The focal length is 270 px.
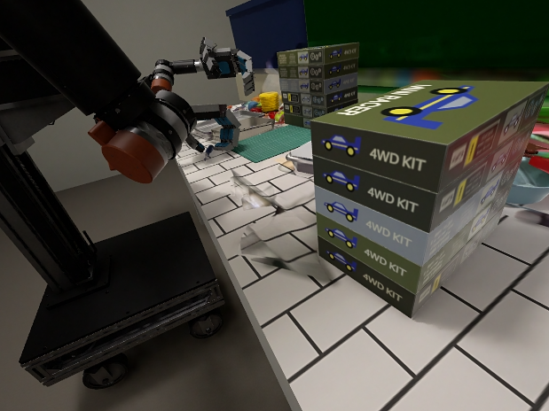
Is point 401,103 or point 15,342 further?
point 15,342

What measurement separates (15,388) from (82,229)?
1.198m

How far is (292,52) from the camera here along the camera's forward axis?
844mm

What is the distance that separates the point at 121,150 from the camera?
39.8 centimetres

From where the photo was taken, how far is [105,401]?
0.967 meters

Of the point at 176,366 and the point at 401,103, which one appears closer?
the point at 401,103

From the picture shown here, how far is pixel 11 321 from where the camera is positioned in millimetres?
1349

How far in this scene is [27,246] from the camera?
82.2 cm

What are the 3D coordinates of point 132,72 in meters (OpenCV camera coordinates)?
(-0.208, -0.196, 0.392)

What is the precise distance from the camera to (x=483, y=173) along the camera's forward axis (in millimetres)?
264

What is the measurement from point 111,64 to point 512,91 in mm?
488

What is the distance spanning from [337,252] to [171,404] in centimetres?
96.1

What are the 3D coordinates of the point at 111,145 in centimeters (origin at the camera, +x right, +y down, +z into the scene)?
(-24.4, -9.0, 39.9)

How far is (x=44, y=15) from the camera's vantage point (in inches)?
12.24

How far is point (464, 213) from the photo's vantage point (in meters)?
0.274

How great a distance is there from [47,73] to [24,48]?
0.031 metres

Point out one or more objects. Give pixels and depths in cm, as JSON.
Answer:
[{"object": "model kit box", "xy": [332, 68], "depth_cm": 77.7}]

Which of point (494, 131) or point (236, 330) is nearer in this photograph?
point (494, 131)
